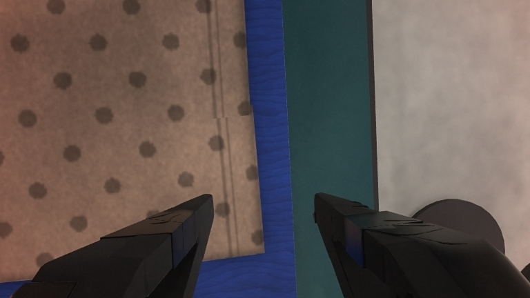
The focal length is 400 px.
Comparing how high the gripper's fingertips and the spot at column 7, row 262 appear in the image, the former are higher.
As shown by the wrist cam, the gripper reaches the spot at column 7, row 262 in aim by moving down.
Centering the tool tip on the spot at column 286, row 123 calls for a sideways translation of 0.012 meters right.
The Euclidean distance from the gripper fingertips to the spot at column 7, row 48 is 0.146 meters.
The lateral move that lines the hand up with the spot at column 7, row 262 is 0.130 meters left.
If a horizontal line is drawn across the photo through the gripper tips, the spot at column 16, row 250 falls below it.
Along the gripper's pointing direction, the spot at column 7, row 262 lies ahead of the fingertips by 0.016 meters.
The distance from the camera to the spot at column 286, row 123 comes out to 0.221 meters.
